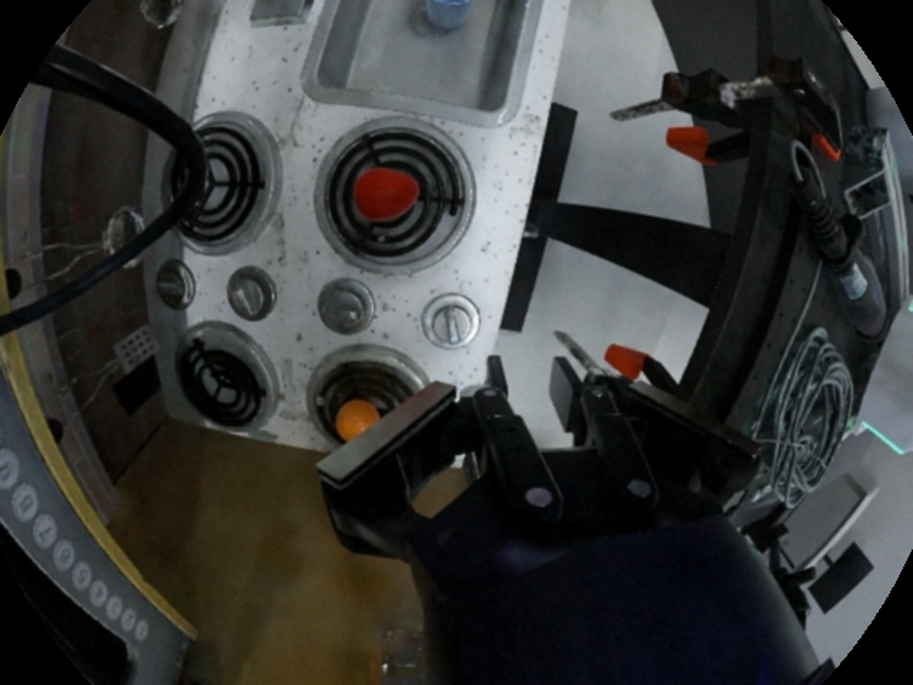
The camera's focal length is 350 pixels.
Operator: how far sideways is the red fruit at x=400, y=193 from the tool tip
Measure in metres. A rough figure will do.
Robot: left 0.07
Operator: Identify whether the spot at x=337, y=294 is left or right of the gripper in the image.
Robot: left
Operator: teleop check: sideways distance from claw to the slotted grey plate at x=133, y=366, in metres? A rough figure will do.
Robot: left 0.31
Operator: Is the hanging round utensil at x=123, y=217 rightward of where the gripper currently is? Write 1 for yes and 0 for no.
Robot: 0
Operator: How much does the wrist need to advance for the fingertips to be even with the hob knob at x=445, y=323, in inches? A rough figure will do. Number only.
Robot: 5
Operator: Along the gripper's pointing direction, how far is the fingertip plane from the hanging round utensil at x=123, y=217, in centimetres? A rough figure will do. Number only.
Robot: 3
